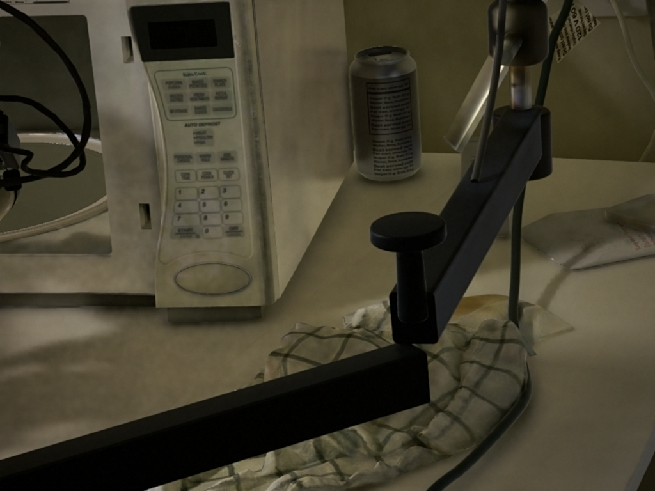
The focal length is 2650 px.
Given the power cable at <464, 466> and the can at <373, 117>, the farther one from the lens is the can.
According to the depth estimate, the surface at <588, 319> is 2.2 m from the camera.
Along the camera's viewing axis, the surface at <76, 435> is 2.1 m out.
